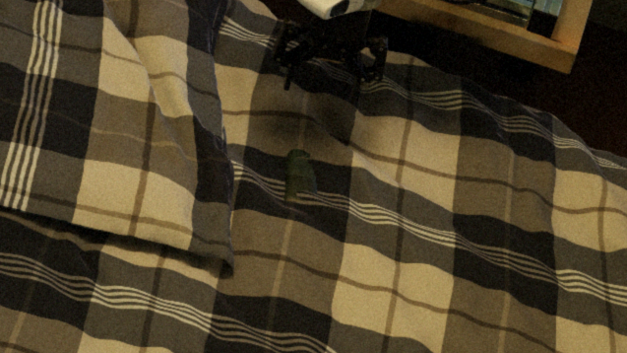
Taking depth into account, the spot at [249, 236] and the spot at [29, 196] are 1 foot apart.
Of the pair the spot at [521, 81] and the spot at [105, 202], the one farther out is the spot at [521, 81].
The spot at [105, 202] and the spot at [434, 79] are 2 feet apart.
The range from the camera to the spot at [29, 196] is 10 feet.
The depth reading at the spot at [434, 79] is 12 feet.
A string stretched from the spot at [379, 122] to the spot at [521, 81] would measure 5 feet.
